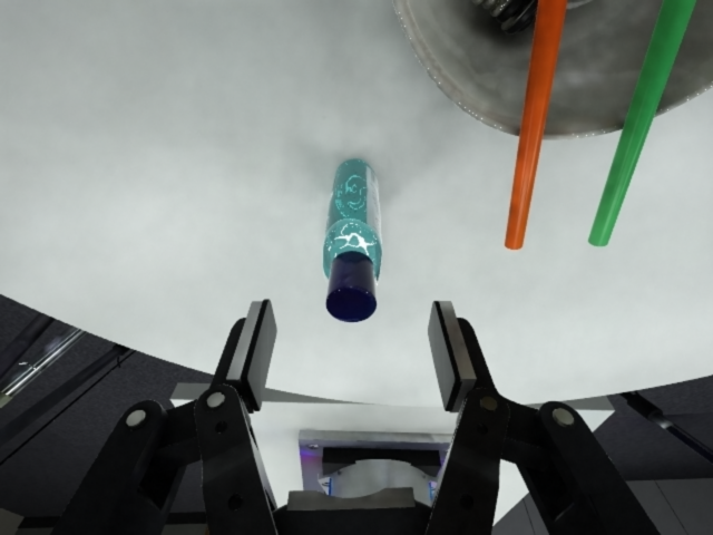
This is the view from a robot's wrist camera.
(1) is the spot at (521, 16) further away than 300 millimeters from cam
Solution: no
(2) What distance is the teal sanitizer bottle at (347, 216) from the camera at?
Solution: 160 millimeters
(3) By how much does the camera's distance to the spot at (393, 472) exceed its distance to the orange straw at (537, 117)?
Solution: 334 millimeters
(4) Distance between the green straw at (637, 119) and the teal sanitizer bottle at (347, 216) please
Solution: 119 millimeters
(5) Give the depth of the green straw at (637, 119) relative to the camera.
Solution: 120 millimeters
